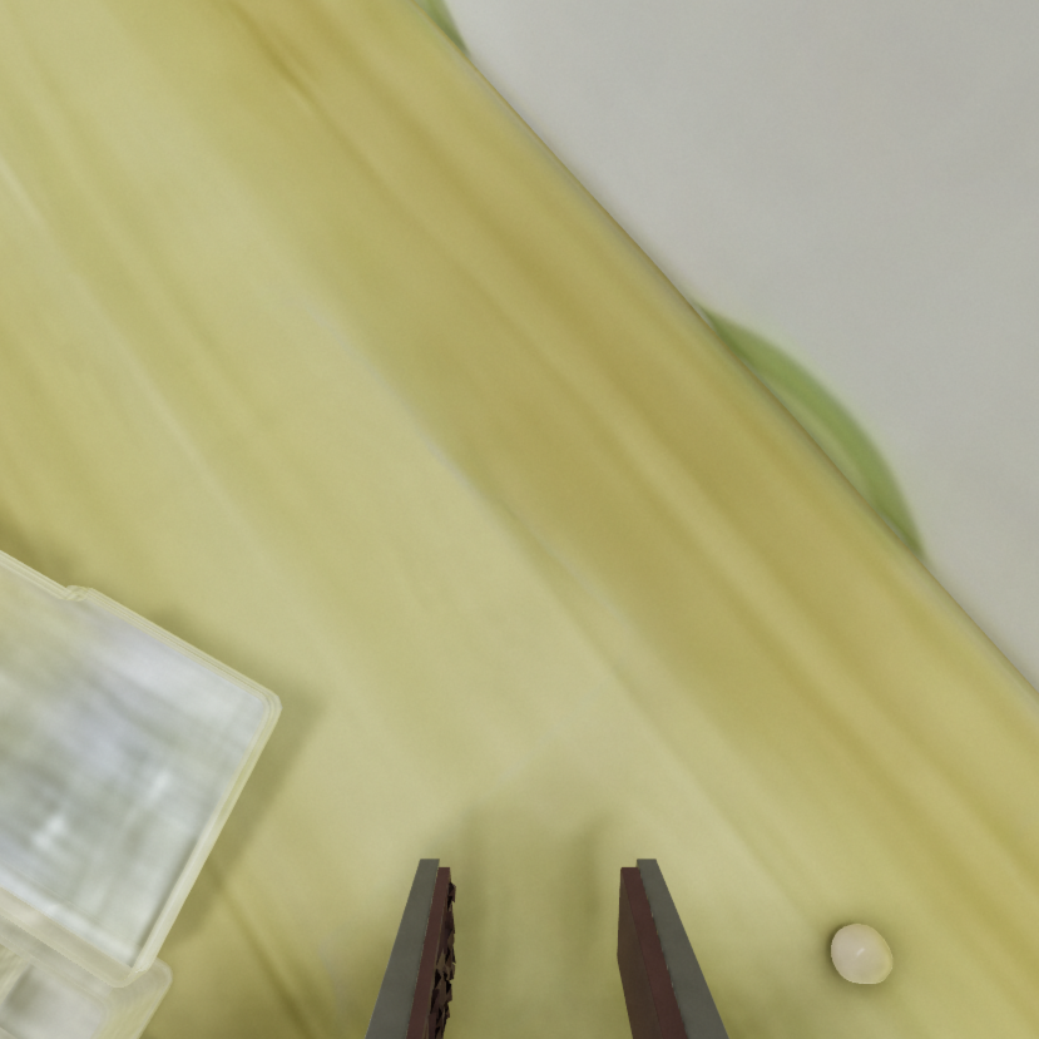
Query: The small pale gemstone at (866,949): how wide? In mm, please. Just the number.
Result: 14
